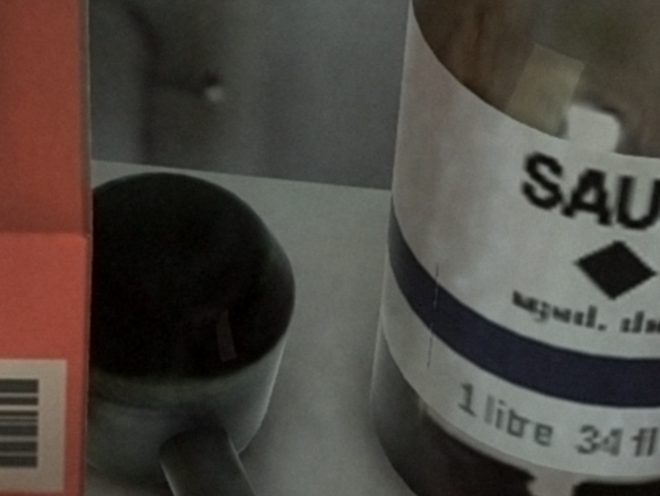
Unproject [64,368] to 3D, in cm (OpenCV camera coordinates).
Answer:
(-4.6, 2.1, 51.6)

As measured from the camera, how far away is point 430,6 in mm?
591

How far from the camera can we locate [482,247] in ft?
1.971

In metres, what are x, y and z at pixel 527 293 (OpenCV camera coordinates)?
(0.040, 0.009, 0.600)

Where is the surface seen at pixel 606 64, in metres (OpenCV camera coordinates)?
(0.052, -0.035, 0.563)

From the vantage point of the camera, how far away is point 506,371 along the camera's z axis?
61.6 centimetres

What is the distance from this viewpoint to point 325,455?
2.188ft

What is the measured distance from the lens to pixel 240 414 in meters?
0.649

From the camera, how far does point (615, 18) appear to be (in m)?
0.561

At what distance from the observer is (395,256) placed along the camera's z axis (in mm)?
637

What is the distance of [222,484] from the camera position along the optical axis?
0.631m

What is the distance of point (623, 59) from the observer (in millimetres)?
562
